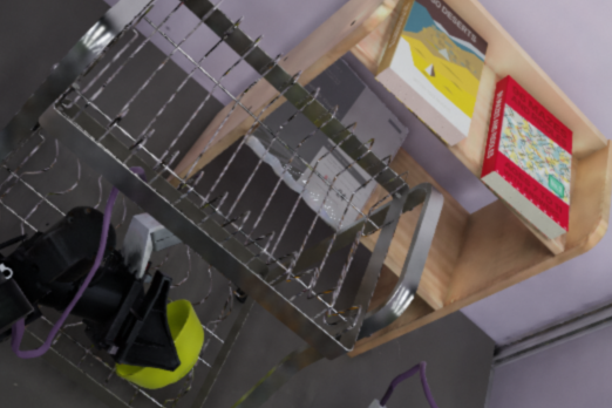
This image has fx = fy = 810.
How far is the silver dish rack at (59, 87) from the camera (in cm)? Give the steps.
Actual span ≈ 37.7 cm
Edges: (42, 84), (329, 359)
Apparent span = √((329 − 42)² + (359 − 84)²) = 397 px
Distance from the camera = focal length × actual span ÷ apparent span = 810 × 37.7 ÷ 397 = 76.9 cm
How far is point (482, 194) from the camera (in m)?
1.35
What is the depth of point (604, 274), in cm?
139.9
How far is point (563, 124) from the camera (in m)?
1.13
